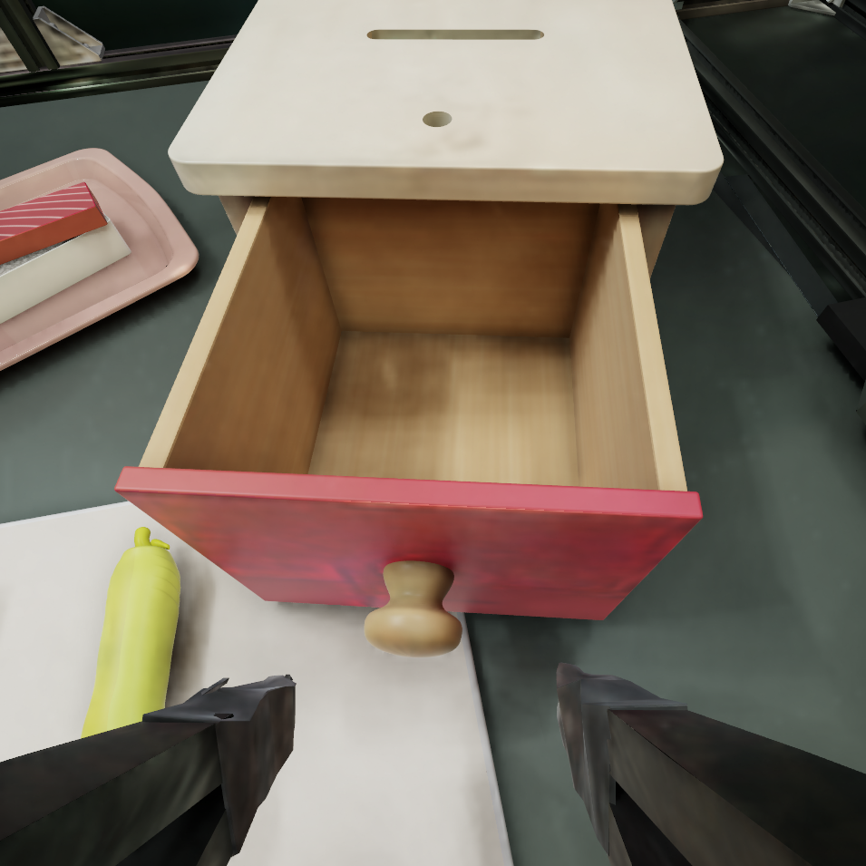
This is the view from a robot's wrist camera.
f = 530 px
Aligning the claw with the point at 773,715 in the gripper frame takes 10.6 cm right and 4.4 cm down.
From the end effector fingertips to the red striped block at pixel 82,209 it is 27.6 cm.
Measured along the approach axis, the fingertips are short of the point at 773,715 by 5.1 cm.
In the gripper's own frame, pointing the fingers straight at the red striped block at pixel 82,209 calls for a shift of 17.3 cm left and 13.8 cm up.
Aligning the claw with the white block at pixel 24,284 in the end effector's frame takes 20.4 cm left and 10.3 cm up.
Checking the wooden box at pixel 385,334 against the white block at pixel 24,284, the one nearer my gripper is the wooden box.
